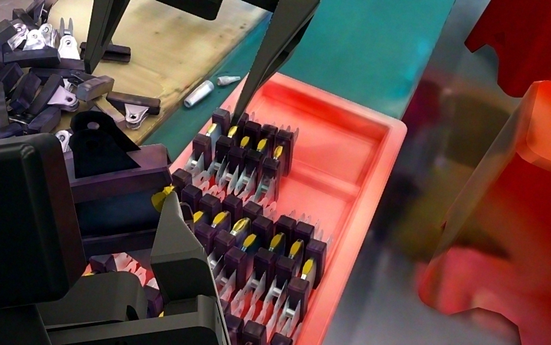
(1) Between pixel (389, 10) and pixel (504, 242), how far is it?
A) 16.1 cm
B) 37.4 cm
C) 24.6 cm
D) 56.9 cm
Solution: D
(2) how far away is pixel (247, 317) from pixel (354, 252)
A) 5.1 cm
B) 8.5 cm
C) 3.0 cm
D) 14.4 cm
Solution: D
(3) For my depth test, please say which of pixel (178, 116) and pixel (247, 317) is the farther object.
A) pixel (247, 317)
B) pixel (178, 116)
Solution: B
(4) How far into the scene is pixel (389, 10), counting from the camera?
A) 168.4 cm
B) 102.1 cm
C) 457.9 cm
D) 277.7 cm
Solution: B
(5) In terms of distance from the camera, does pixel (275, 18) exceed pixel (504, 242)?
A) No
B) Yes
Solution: A
